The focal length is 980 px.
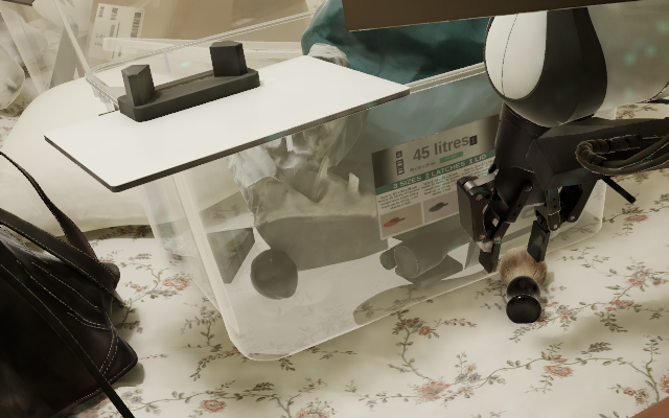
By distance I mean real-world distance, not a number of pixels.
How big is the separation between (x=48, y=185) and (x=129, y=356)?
0.358m

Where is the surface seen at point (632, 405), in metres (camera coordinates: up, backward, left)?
(-0.172, -0.858, -0.260)

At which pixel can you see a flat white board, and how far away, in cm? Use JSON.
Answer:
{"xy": [320, 89], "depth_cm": 96.2}

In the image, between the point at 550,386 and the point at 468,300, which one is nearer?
the point at 550,386

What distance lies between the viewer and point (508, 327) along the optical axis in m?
1.018

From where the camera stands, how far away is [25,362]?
0.947 m

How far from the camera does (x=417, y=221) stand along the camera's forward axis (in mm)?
1037

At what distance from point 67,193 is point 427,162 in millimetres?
527

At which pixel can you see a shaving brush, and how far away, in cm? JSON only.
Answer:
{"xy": [528, 295], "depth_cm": 101.3}

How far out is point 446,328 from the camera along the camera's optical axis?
1.023 metres

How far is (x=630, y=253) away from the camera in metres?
1.110

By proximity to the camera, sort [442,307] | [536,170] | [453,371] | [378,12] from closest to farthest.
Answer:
[378,12], [536,170], [453,371], [442,307]

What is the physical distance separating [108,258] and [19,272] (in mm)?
339

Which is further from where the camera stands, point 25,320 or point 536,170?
point 25,320

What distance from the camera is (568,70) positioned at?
64.5 centimetres

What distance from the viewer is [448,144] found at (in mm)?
1016

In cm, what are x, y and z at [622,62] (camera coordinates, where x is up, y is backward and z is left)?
(9.9, -66.1, -19.3)

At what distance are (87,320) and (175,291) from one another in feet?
0.573

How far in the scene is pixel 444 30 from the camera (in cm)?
101.6
